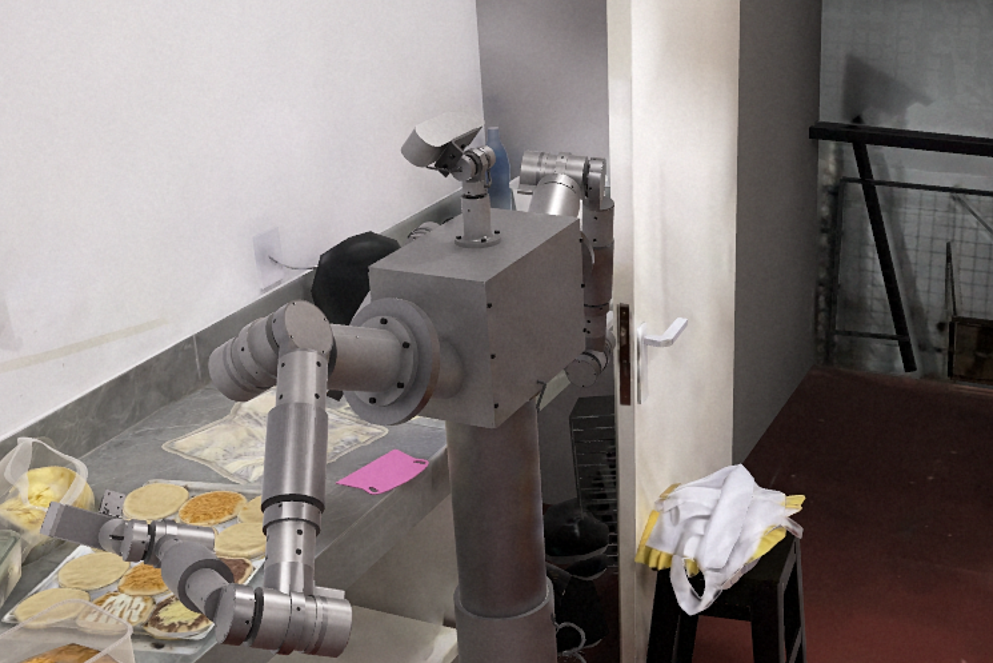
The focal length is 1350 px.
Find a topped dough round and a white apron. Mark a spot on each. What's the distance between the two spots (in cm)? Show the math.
Topped dough round: pixel (231, 503), depth ≈ 225.1 cm
White apron: pixel (735, 530), depth ≈ 284.6 cm
Difference across the image ≈ 87.9 cm
Depth difference = 284.6 - 225.1 = 59.5 cm
Distance = sqrt(difference across the image^2 + depth difference^2) = sqrt(87.9^2 + 59.5^2) = 106.1 cm
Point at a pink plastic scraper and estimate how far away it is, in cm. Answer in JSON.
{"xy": [375, 478], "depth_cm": 235.0}
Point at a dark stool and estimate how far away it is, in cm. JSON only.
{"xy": [768, 590], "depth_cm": 285.9}
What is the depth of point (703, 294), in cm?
323.8
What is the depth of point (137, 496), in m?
2.275
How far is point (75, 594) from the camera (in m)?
2.015
